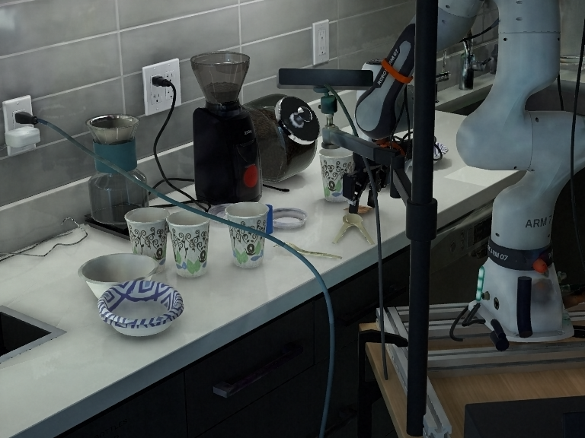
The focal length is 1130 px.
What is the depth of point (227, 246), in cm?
237.1
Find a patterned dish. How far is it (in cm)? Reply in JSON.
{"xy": [127, 331], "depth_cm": 196.6}
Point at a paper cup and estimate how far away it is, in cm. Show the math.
Location: (187, 236)
Endpoints: (172, 247), (208, 239)
Apparent size = sqrt((208 - 172)^2 + (247 - 239)^2) = 37 px
True size: about 7.2 cm
Depth = focal length * true size / apparent size = 1130 * 7.2 / 37 = 219.9 cm
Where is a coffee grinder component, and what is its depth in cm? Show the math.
Location: (234, 58)
Endpoints: (190, 57), (249, 57)
Apparent size = 249 - 190 = 59 px
True size: about 13.4 cm
Depth = focal length * true size / apparent size = 1130 * 13.4 / 59 = 256.6 cm
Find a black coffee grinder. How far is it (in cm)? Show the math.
Location: (218, 177)
Endpoints: (192, 133), (255, 131)
Apparent size = sqrt((255 - 192)^2 + (133 - 131)^2) = 63 px
True size: about 14.5 cm
Depth = focal length * true size / apparent size = 1130 * 14.5 / 63 = 260.1 cm
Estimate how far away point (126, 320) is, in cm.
193.9
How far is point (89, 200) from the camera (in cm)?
249.6
